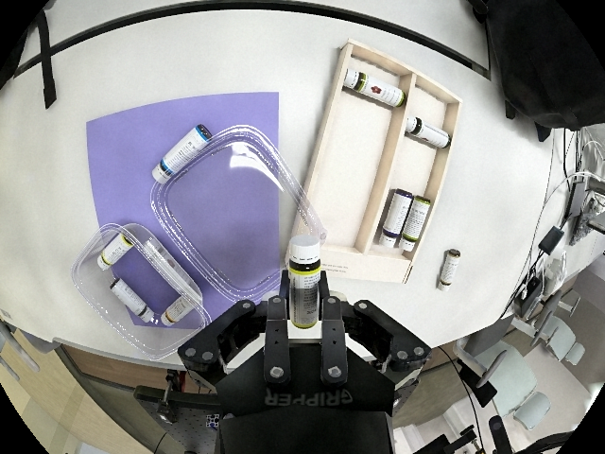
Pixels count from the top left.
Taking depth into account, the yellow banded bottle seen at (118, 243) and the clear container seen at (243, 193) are 179 mm apart.
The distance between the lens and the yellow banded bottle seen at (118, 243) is 230 mm.
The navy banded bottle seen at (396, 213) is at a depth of 283 mm.
